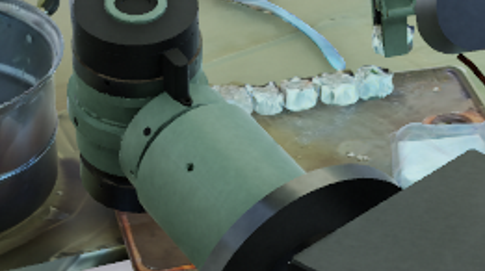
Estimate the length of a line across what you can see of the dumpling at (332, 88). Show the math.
Real span: about 3.7 cm
Edges: (318, 90), (356, 85)
Span in pixels = sqrt((356 - 318)^2 + (90 - 85)^2) = 38 px
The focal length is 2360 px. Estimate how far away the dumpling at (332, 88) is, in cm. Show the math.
Depth = focal length * real span / span in pixels = 2360 * 3.7 / 38 = 229.8 cm
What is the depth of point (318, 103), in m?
2.250
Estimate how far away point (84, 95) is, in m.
1.584
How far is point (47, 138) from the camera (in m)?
2.091
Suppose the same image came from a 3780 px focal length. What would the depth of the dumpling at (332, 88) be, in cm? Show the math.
Depth = focal length * real span / span in pixels = 3780 * 3.7 / 38 = 368.1 cm
